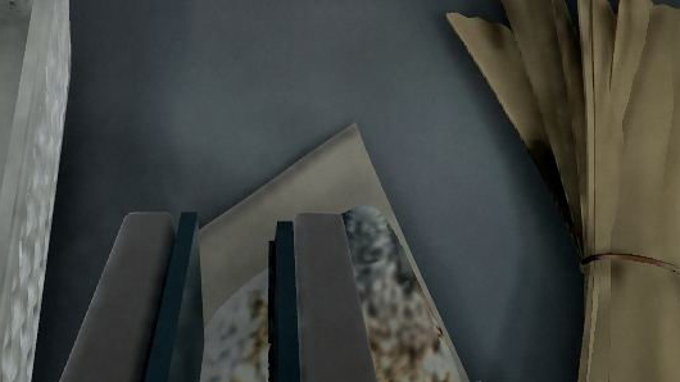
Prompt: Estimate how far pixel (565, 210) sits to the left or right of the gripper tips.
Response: Approximately 8.8cm right.

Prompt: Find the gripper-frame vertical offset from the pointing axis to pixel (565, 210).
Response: The gripper should go 4.9cm down.

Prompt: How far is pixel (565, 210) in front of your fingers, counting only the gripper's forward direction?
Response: Pixel (565, 210) is 11.2cm ahead.

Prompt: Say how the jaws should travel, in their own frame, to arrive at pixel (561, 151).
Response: Shift 9.0cm right, 3.8cm down and 12.8cm forward.

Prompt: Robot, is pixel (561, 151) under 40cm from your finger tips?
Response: yes

